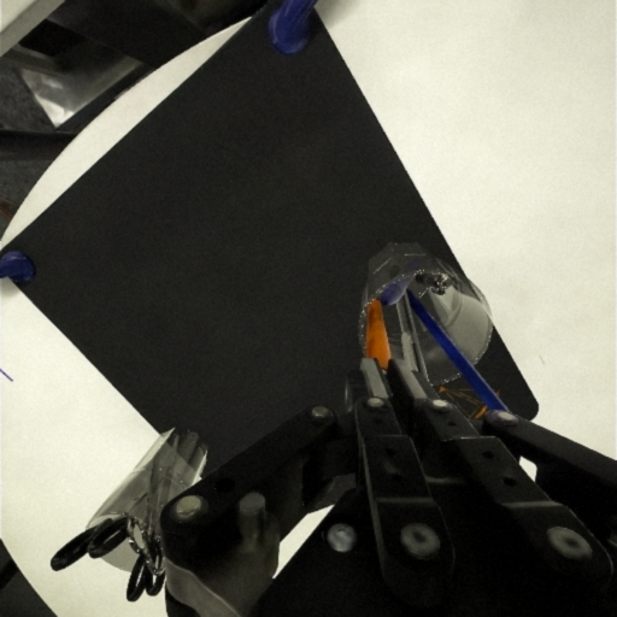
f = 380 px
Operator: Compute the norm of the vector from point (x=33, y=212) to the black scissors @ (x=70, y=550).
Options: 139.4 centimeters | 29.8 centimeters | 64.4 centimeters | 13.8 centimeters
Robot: 29.8 centimeters
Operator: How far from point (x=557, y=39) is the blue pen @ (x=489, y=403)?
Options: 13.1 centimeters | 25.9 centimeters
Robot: 25.9 centimeters
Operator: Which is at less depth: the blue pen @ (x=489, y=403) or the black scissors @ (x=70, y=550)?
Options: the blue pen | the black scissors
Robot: the blue pen
